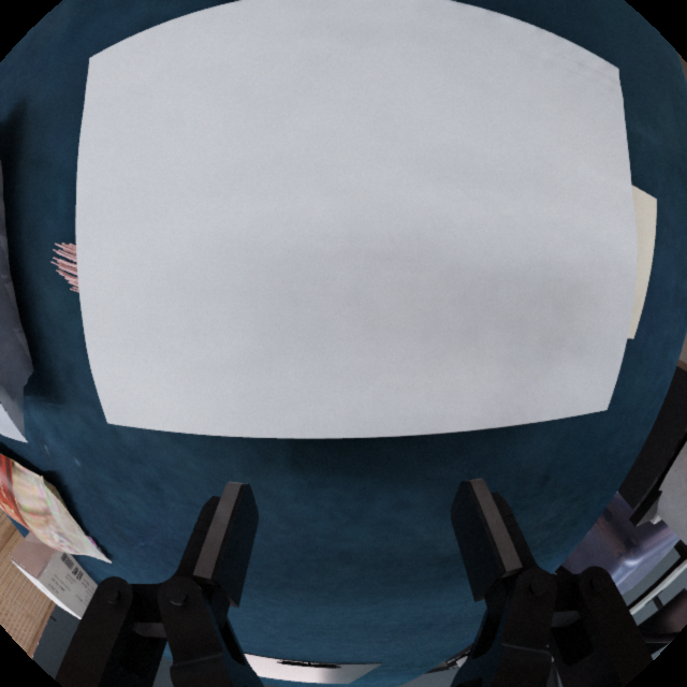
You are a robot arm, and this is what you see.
Q: From where this photo was taken, how far away is point x=413, y=619?
A: Its depth is about 20.3 centimeters.
Q: From this vantage point, how far off is point x=346, y=280?
A: Approximately 8.1 centimeters.
Q: Less than 9.5 centimeters from the camera: is that where point x=554, y=494 is?
A: No
Q: Give me the direct distance from point x=441, y=494 to point x=554, y=494.
A: Estimated: 8.4 centimeters.
Q: Need depth of point x=552, y=161 from the camera.
A: Roughly 7.0 centimeters.
Q: I need to know: is point x=441, y=494 nearer the camera than point x=505, y=386 is?
A: No
